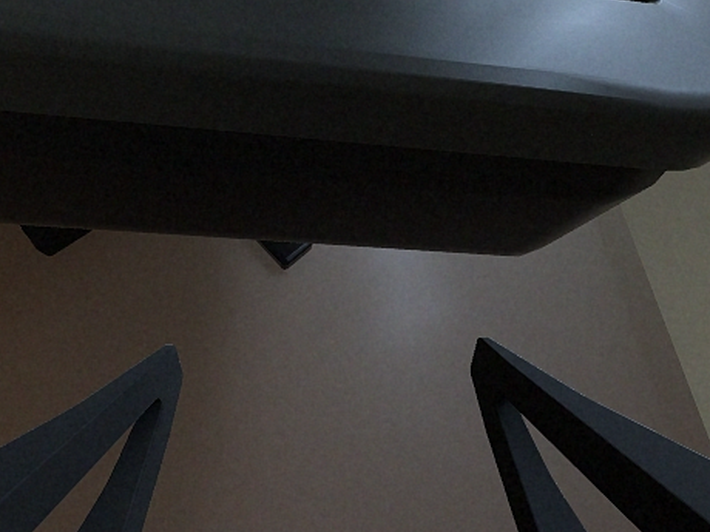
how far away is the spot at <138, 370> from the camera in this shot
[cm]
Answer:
That's 8.8cm.
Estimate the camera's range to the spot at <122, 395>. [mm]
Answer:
It's 78mm away.
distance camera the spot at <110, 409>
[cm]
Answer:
I'd estimate 7.4cm.
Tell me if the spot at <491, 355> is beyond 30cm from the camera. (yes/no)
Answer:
No
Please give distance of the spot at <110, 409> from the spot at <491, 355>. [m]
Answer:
I get 0.092m.
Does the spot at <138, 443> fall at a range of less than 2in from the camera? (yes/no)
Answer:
No
